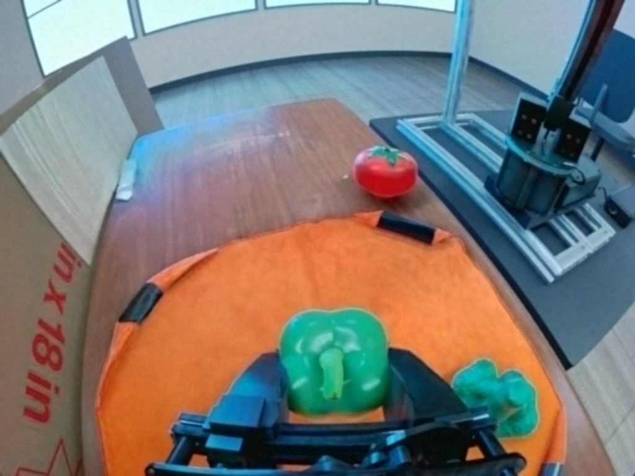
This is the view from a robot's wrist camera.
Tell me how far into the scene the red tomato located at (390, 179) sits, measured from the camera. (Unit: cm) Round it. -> 25 centimetres
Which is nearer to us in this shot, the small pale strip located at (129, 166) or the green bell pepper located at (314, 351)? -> The green bell pepper
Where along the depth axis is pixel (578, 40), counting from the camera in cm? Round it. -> 14 centimetres
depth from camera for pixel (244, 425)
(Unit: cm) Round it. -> 7 centimetres
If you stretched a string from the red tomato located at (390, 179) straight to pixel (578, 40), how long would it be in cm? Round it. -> 21 centimetres
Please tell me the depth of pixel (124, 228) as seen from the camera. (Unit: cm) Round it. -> 27 centimetres
